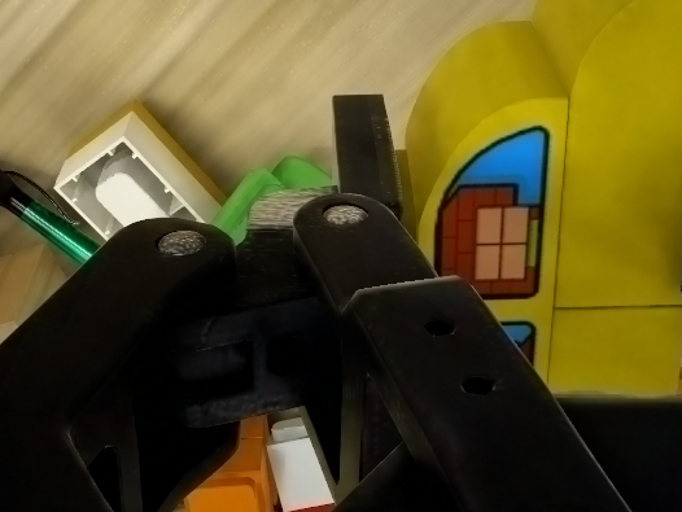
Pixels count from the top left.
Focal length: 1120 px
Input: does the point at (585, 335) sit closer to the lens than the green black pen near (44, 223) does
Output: Yes
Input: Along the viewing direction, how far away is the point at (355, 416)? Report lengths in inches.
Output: 4.2in
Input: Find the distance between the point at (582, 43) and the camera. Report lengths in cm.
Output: 14.2cm
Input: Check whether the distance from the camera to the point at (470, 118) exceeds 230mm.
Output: No
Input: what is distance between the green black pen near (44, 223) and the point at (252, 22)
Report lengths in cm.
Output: 10.3cm
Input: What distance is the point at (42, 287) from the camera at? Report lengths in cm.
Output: 40.4cm
